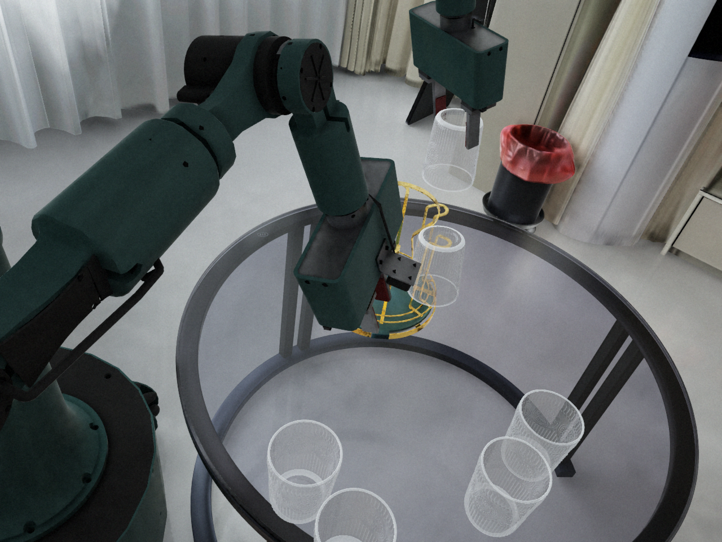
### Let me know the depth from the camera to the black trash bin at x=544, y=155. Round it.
Somewhere near 169 centimetres.

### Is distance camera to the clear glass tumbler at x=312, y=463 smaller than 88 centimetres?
yes

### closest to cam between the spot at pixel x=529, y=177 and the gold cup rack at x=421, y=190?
I'd say the gold cup rack at x=421, y=190.

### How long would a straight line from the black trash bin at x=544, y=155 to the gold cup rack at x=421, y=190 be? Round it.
Roughly 105 centimetres in a straight line.

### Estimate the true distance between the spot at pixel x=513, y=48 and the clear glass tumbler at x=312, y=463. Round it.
About 161 centimetres.

